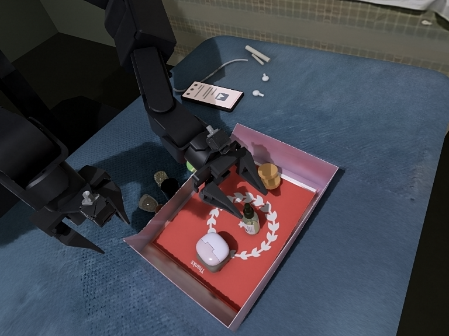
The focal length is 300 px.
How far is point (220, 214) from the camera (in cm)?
57.6
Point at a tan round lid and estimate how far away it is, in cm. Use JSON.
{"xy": [265, 174], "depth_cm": 57.8}
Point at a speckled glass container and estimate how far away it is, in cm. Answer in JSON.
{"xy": [151, 205], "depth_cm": 58.6}
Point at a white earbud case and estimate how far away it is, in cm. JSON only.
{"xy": [207, 245], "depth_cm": 49.3}
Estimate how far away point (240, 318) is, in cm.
43.8
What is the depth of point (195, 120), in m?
0.526
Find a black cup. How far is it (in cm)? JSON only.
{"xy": [173, 185], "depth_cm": 61.5}
